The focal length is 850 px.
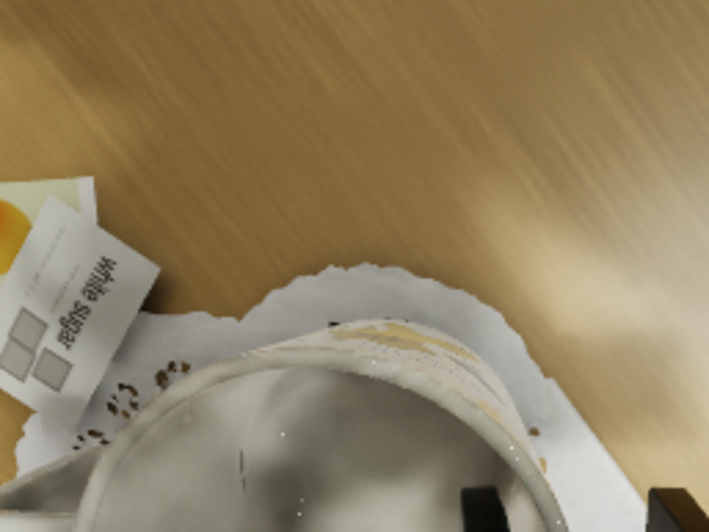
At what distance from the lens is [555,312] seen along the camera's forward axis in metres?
0.225

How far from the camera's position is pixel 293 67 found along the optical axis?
23.1 centimetres

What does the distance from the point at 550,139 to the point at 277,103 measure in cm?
7.3

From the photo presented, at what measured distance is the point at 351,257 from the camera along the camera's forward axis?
0.766 feet

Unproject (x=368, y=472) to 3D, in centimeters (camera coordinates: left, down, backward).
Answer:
(-0.4, 5.8, -23.1)

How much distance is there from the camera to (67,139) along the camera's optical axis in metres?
0.244

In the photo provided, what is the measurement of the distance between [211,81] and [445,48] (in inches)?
2.49

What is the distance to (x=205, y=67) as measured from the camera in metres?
0.235

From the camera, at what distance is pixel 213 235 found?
0.240 meters

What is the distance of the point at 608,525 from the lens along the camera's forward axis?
0.227 metres

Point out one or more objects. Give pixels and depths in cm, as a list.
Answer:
- sugar packet [70,299]: 24.2 cm

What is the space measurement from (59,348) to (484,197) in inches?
4.96

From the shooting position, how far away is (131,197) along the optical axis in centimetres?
24.3

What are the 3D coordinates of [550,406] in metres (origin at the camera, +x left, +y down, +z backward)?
(-0.053, 0.038, -0.224)
